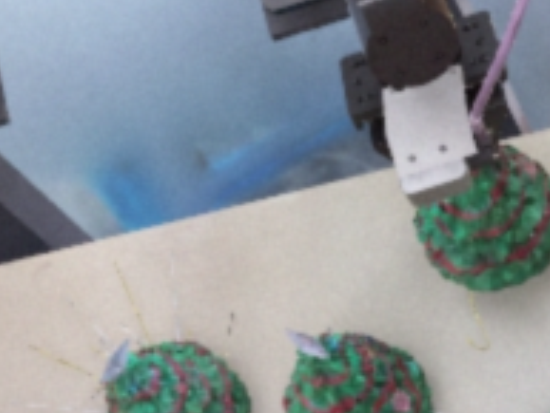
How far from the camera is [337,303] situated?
2038 mm

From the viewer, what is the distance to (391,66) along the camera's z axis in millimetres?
1673

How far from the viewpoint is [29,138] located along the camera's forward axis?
115.00 inches

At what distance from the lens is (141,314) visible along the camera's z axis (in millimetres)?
2070

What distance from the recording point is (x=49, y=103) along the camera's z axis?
9.602 ft

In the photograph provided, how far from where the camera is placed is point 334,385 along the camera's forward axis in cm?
189.0

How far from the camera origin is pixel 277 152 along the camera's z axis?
2.853 m

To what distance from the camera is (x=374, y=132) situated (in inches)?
70.86
